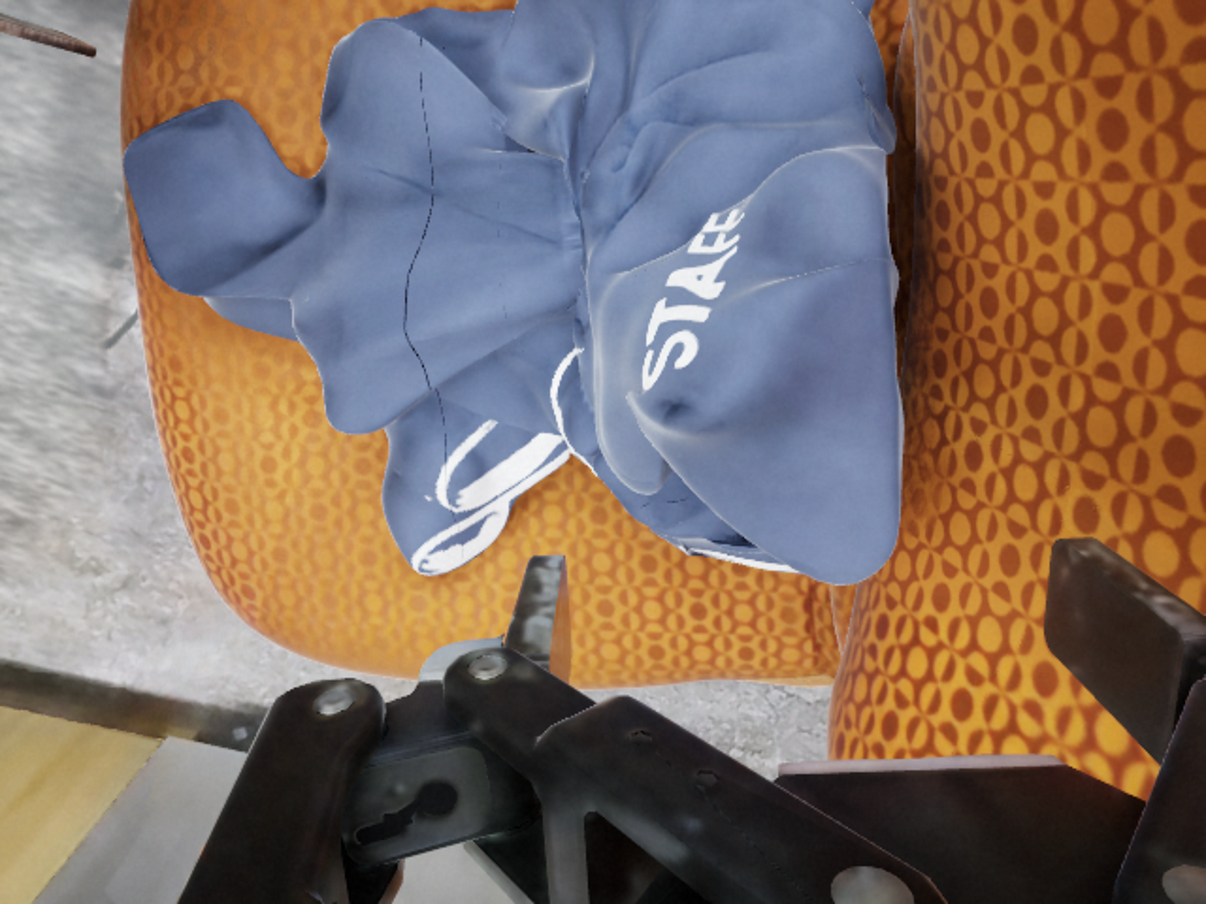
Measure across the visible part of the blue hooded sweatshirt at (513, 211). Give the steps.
Actual span ≈ 27.2 cm
Edges: (513, 11), (513, 504)
Span in the image = 504 - 11 = 493 px
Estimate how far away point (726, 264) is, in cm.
29.2
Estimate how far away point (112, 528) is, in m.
1.112
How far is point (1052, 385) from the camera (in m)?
0.293
